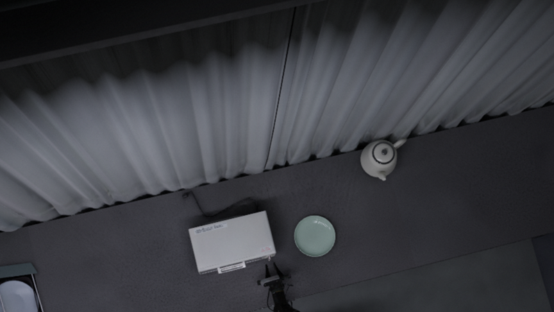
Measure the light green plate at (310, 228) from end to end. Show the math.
Real span: about 19.3 cm
Endpoints: (314, 215), (314, 256)
Span in pixels = 256 - 215 = 41 px
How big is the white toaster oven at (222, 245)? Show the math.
Real span: about 35.9 cm
Endpoints: (193, 252), (271, 234)
Span in pixels = sqrt((271 - 193)^2 + (252 - 234)^2) = 80 px
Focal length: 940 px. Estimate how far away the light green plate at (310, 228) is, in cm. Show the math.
Depth = focal length * real span / span in pixels = 940 * 19.3 / 41 = 442.5 cm
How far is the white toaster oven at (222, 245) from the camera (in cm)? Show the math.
Depth = focal length * real span / span in pixels = 940 * 35.9 / 80 = 421.8 cm
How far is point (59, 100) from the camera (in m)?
2.558
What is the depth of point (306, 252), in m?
4.427
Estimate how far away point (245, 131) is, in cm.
363.1
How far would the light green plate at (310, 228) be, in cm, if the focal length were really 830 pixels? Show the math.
Depth = focal length * real span / span in pixels = 830 * 19.3 / 41 = 390.7 cm
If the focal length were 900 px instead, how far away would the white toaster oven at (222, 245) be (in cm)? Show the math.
Depth = focal length * real span / span in pixels = 900 * 35.9 / 80 = 403.9 cm
